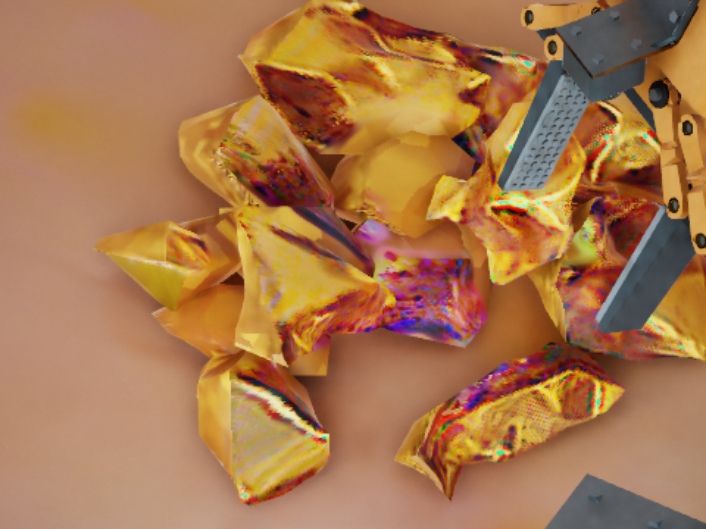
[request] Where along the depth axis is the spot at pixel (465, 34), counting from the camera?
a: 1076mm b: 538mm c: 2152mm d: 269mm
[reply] a
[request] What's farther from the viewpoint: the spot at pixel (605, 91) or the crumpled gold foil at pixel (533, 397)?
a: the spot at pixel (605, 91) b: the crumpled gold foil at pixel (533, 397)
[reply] b
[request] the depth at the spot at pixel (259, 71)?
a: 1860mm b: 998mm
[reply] b
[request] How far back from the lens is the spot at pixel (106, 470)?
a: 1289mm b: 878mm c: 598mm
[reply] b
